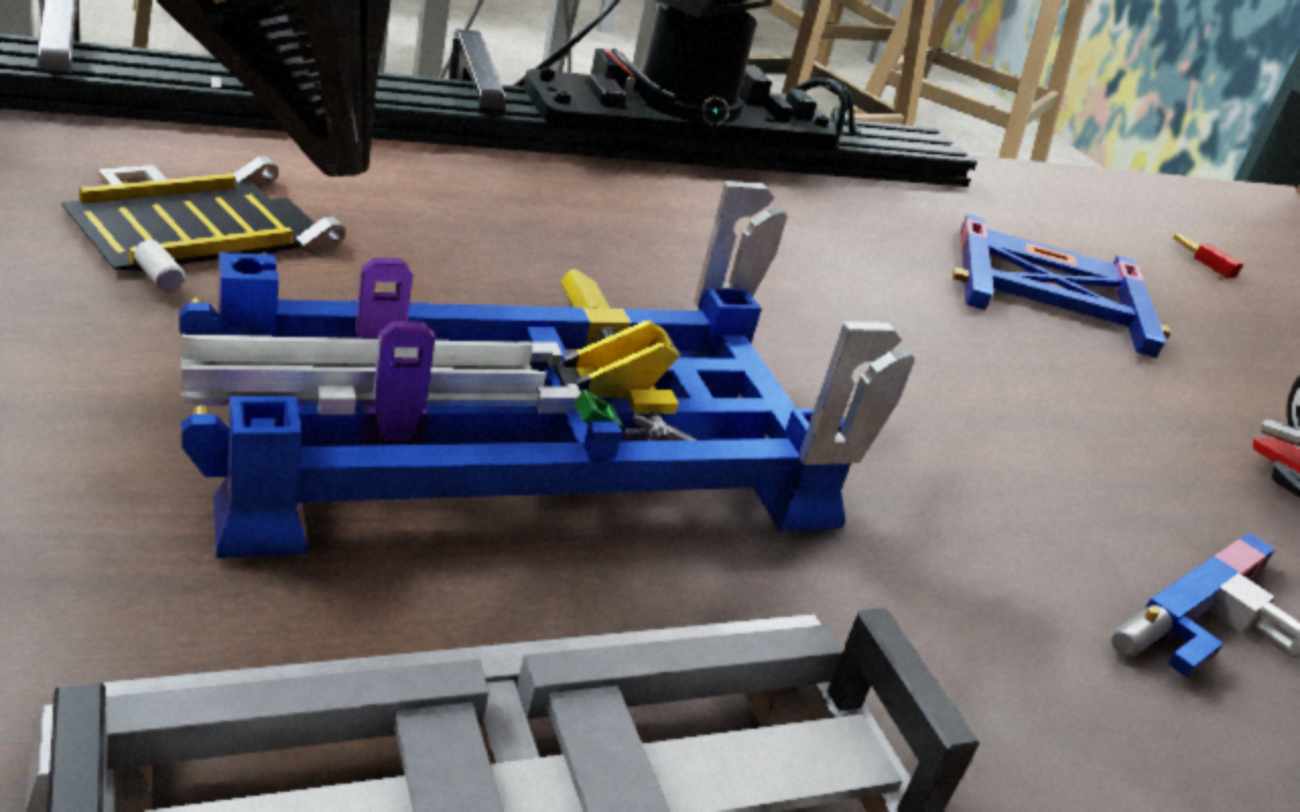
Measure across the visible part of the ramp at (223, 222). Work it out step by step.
True span ≈ 10.0 cm
Endpoints: (85, 234), (308, 216)
Apparent span = √((308 − 85)² + (234 − 216)²) = 224 px
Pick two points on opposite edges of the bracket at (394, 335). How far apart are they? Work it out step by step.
True span ≈ 6.3 cm
Endpoints: (376, 257), (416, 424)
Apparent span = √((416 − 376)² + (424 − 257)²) = 172 px
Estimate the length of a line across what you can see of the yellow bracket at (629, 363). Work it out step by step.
True span ≈ 4.1 cm
Endpoints: (576, 387), (672, 345)
Apparent span = √((672 − 576)² + (387 − 345)²) = 105 px
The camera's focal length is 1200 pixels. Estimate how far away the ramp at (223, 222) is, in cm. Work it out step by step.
Depth = focal length × true span ÷ apparent span = 1200 × 10.0 ÷ 224 = 53.6 cm
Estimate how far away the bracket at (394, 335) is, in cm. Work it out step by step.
Depth = focal length × true span ÷ apparent span = 1200 × 6.3 ÷ 172 = 44.0 cm
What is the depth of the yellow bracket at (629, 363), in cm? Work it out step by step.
Depth = focal length × true span ÷ apparent span = 1200 × 4.1 ÷ 105 = 46.9 cm
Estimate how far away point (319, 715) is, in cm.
29.2
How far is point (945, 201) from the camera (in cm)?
80.2
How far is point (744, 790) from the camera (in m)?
0.309
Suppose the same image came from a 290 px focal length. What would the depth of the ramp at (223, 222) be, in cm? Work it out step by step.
Depth = focal length × true span ÷ apparent span = 290 × 10.0 ÷ 224 = 12.9 cm
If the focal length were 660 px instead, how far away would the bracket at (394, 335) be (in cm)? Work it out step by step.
Depth = focal length × true span ÷ apparent span = 660 × 6.3 ÷ 172 = 24.2 cm
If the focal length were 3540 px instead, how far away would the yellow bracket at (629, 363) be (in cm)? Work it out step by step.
Depth = focal length × true span ÷ apparent span = 3540 × 4.1 ÷ 105 = 138.2 cm
